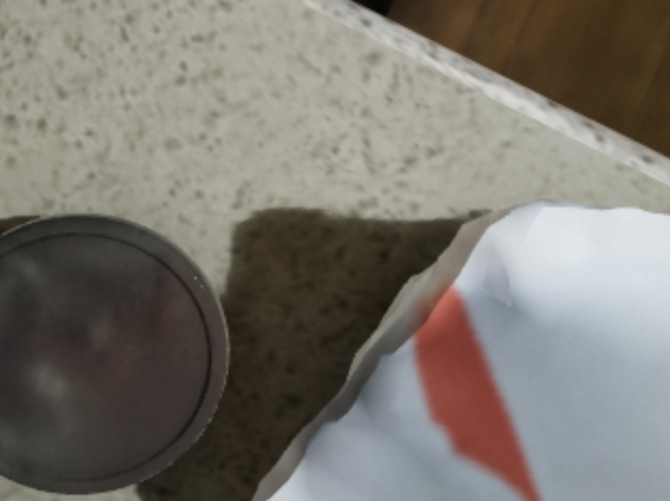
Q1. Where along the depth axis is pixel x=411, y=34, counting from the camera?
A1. 34.9 cm.

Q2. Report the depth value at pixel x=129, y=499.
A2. 36.5 cm.

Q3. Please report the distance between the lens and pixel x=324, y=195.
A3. 35.1 cm.

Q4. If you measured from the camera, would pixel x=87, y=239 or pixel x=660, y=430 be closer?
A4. Pixel x=660, y=430.

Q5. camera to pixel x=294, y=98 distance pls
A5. 34.3 cm.

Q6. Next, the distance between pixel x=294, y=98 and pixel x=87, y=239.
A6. 10.6 cm.

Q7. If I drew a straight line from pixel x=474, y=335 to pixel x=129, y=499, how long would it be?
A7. 20.0 cm.

